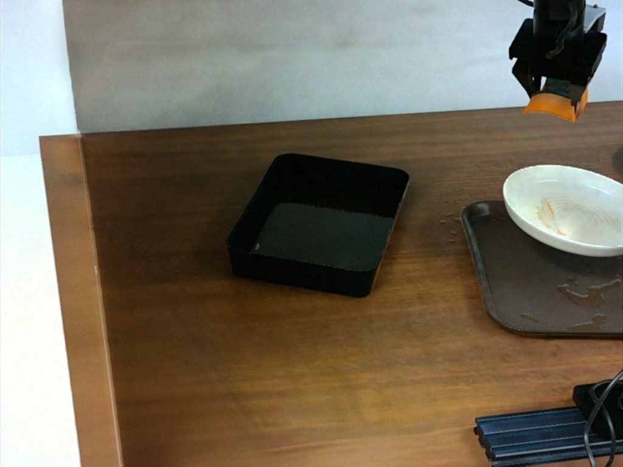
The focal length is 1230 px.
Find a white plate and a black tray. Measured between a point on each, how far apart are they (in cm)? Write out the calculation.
White plate: pixel (555, 197), depth: about 152.3 cm
Black tray: pixel (304, 242), depth: about 153.9 cm
Offset in the image plane: about 31.6 cm
Depth offset = 153.9 - 152.3 = 1.6 cm
Straight-line distance = sqrt(offset in the image plane^2 + depth offset^2) = sqrt(31.6^2 + 1.6^2) = 31.6 cm
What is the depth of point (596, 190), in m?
1.55
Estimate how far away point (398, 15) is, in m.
1.81
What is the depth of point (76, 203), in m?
1.61
